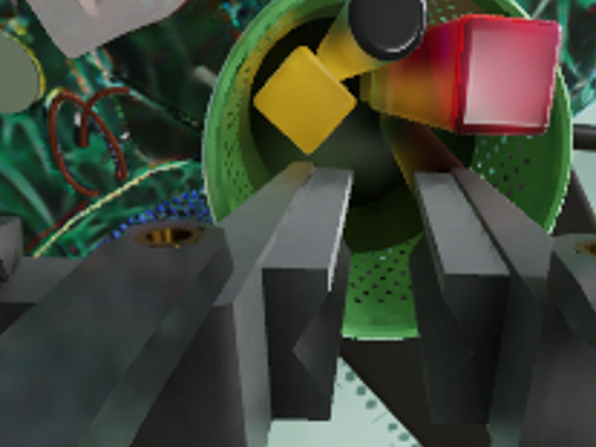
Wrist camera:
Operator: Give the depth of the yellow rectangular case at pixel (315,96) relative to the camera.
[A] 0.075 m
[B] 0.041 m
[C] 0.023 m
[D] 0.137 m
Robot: [D] 0.137 m
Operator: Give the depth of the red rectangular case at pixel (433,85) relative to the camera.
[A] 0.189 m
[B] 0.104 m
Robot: [B] 0.104 m
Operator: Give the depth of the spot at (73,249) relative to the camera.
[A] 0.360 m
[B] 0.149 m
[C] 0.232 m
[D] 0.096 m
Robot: [C] 0.232 m
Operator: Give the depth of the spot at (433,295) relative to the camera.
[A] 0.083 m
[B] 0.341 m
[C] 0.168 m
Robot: [A] 0.083 m
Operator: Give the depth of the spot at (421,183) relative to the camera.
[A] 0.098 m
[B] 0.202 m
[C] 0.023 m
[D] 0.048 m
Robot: [A] 0.098 m
